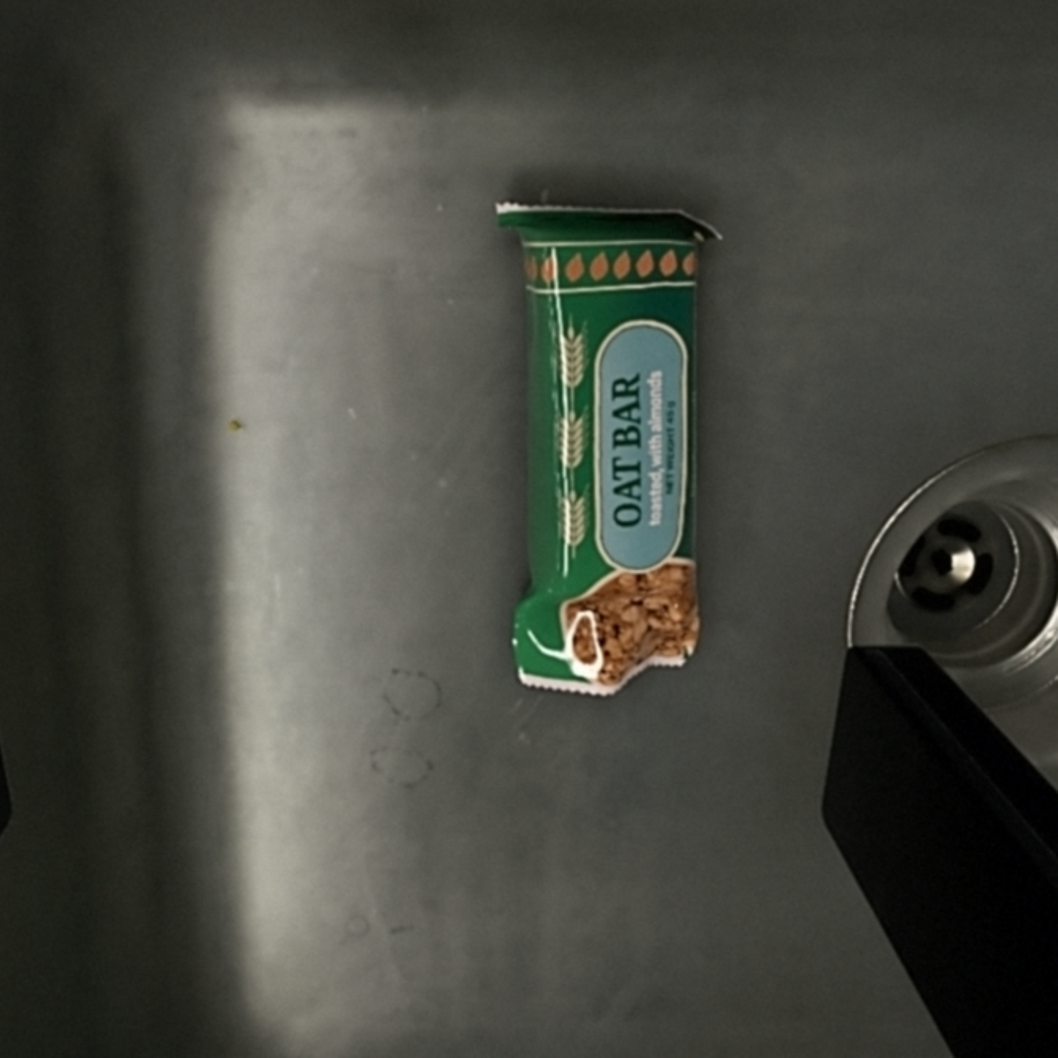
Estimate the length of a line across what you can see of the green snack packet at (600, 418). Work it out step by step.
Real span: about 13.1 cm
Endpoints: (590, 692), (608, 209)
Apparent span = sqrt((608 - 590)^2 + (692 - 209)^2) = 483 px
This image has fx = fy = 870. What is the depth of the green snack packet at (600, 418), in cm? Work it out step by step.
Depth = focal length * real span / apparent span = 870 * 13.1 / 483 = 23.6 cm
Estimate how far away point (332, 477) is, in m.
0.245
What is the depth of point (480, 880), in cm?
26.7
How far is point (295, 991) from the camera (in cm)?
27.0
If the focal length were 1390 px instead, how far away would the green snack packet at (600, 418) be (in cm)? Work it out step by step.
Depth = focal length * real span / apparent span = 1390 * 13.1 / 483 = 37.7 cm
